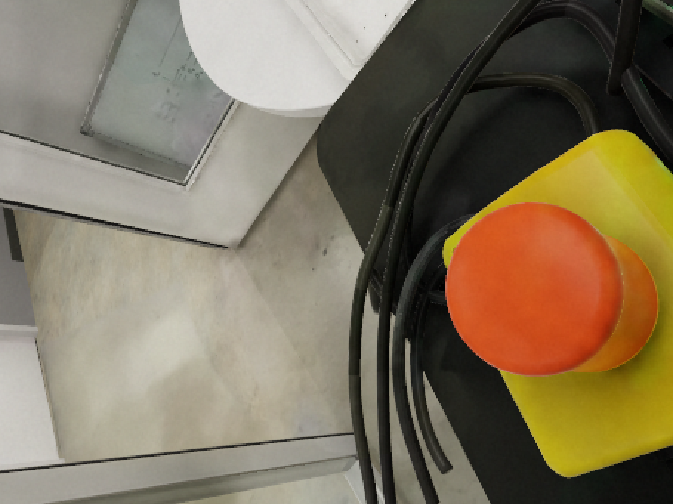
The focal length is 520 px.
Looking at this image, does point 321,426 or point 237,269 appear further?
point 237,269

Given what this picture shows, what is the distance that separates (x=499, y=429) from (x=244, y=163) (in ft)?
5.063

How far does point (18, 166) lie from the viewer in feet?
4.518

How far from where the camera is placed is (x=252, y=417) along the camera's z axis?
5.591 ft

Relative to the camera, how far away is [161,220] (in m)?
1.687

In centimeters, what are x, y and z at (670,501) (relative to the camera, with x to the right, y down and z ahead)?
(10.7, 8.0, 16.0)

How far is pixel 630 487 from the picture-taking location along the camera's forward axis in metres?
0.169

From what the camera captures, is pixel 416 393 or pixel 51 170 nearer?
pixel 416 393

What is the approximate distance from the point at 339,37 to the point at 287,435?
1302mm

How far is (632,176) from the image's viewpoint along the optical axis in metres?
0.135

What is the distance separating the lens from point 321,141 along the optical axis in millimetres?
315

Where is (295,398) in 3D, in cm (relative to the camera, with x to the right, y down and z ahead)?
(-12.5, 44.5, 157.3)

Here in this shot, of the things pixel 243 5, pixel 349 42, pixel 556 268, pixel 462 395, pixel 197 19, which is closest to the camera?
pixel 556 268

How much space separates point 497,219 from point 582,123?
0.382ft

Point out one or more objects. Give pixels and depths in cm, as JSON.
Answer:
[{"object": "emergency stop button", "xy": [601, 312], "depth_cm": 9.6}]

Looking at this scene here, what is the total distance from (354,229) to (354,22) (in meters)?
0.347

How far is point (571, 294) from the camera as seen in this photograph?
0.099 metres

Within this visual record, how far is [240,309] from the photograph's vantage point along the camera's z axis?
185.5cm
